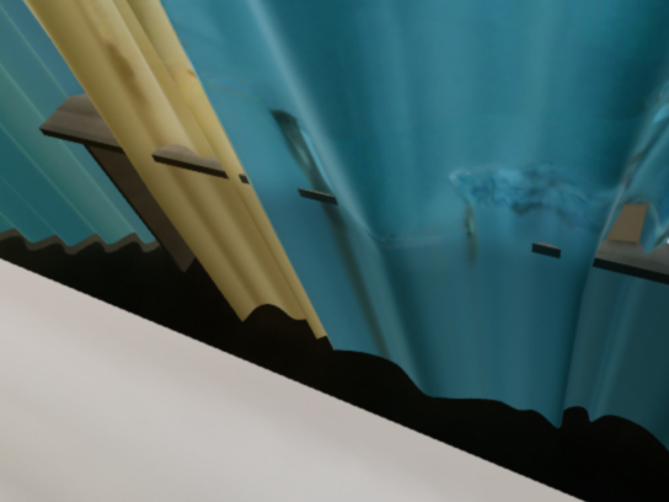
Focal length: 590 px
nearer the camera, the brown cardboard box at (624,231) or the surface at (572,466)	The brown cardboard box at (624,231)
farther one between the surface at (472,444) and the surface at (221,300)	The surface at (221,300)
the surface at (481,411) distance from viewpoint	1.56m
